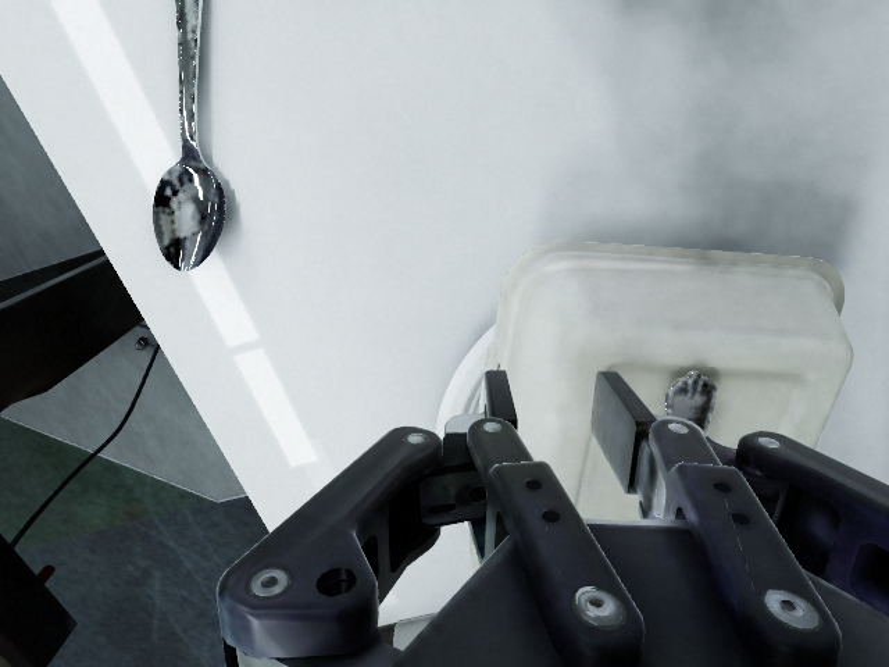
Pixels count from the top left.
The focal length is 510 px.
Q: Looking down the gripper's axis, how far ahead of the tips is the metal spoon seen at x=185, y=241?
A: Still 11.0 centimetres.
Q: Required end-effector translation to point x=556, y=450?
A: The fingertips need to go 1.2 centimetres right, 3.9 centimetres down and 3.1 centimetres forward.
Q: By how much should the gripper move forward to bring its tips level with point x=850, y=318?
A: Still 12.6 centimetres.
Q: how much to nudge the hand left or right for the metal spoon seen at x=185, y=241
A: 17.0 centimetres left or so.
Q: Determine the axial distance between the fingertips and point x=538, y=22.
A: About 10.9 centimetres.
